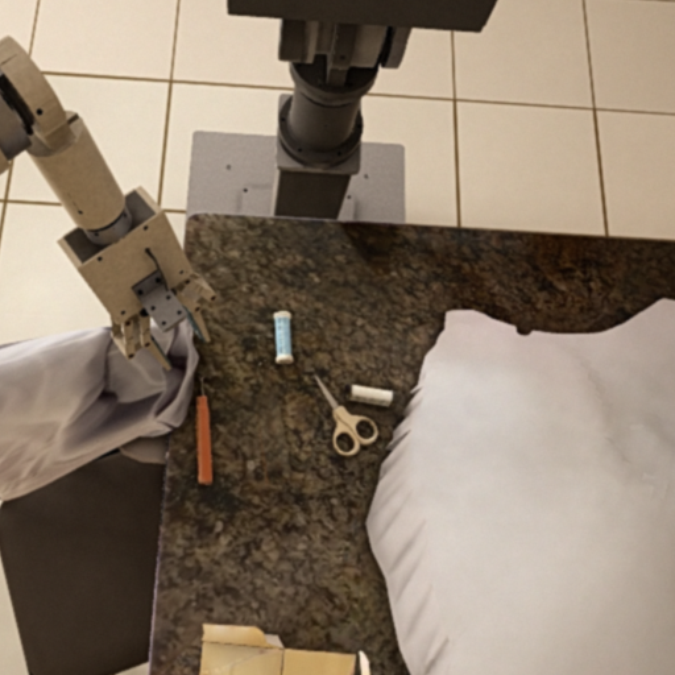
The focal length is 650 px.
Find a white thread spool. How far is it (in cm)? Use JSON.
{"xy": [384, 400], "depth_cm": 76.8}
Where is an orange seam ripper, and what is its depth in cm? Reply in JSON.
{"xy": [203, 463], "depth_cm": 75.1}
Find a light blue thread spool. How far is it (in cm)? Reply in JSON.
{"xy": [284, 318], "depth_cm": 78.8}
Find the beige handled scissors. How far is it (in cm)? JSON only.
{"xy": [339, 411], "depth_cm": 77.3}
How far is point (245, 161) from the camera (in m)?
1.50
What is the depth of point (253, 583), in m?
0.73
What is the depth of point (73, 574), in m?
1.07
